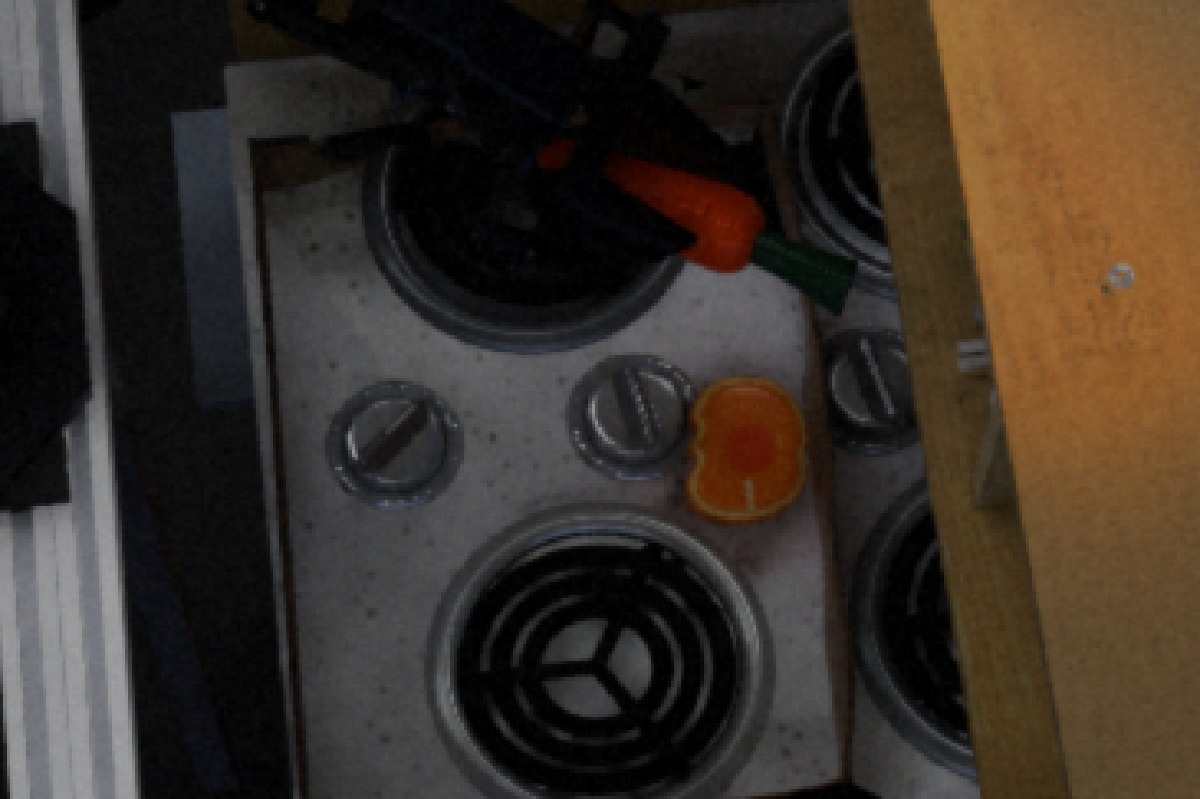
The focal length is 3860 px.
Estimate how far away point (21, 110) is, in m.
1.326
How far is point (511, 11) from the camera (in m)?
1.272
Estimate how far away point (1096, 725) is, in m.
1.067
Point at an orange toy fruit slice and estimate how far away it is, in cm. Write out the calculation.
Location: (764, 468)
Edge pixels: (747, 375), (747, 526)
Span in the image = 526 - 375 = 151 px
True span ≈ 6.1 cm
Depth = focal length * true span / span in the image = 3860 * 6.1 / 151 = 155.9 cm
